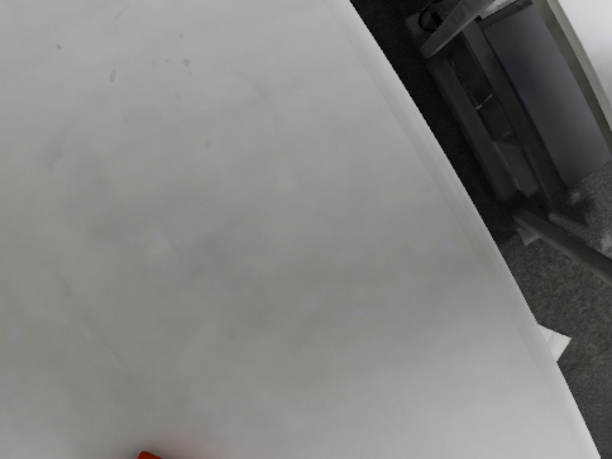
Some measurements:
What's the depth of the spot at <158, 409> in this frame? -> 251 millimetres.
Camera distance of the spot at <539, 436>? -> 231 millimetres.
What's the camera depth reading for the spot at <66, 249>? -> 234 millimetres.
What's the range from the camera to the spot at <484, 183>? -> 1066 millimetres.
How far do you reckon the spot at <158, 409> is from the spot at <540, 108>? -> 915 millimetres.
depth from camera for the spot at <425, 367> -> 226 millimetres.
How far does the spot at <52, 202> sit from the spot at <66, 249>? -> 27 millimetres.
